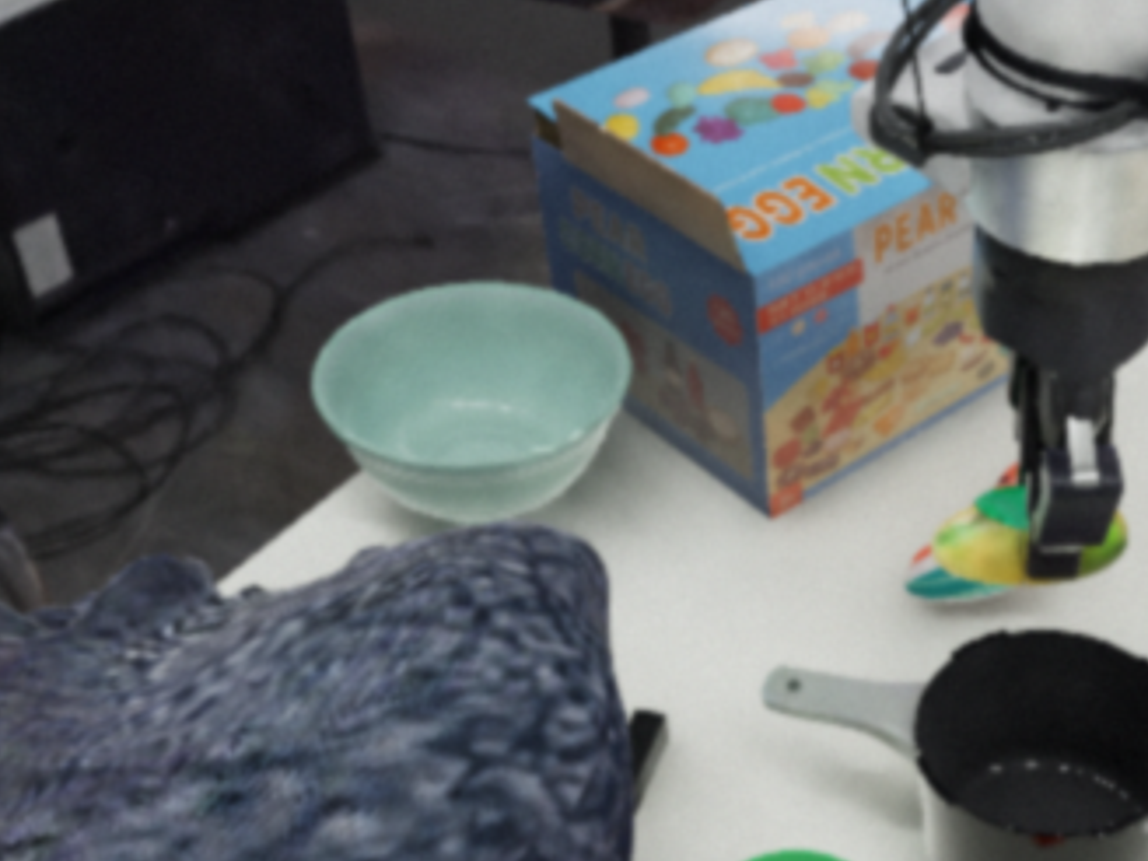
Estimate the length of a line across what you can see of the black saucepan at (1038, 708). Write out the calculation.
Actual size ~ 11.4 cm
Endpoints: (924, 823), (1107, 640)
Size in pixels = sqrt((1107 - 924)**2 + (823 - 640)**2) = 259 px
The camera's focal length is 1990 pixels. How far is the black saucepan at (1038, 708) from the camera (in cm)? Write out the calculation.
Depth = focal length * actual size / size in pixels = 1990 * 11.4 / 259 = 87.6 cm
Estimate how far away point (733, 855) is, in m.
0.901
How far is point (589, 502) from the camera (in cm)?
110.0
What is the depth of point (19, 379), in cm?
254.6
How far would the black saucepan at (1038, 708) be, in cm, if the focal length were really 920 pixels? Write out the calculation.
Depth = focal length * actual size / size in pixels = 920 * 11.4 / 259 = 40.5 cm
